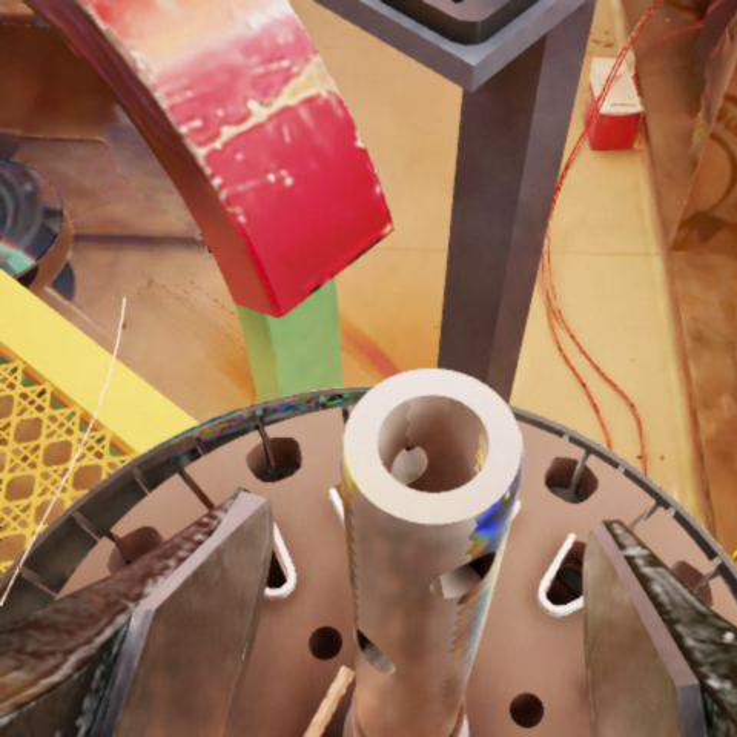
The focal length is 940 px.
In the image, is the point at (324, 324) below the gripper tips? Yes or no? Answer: No.
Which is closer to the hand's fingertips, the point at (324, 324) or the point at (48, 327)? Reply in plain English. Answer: Of the point at (324, 324) and the point at (48, 327), the fingers are closer to the point at (324, 324).
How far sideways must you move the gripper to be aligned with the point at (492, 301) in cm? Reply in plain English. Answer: Measured left/right from the fingertips, the point at (492, 301) sits 0.1 cm to the right.
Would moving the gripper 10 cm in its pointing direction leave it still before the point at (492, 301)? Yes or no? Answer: Yes.
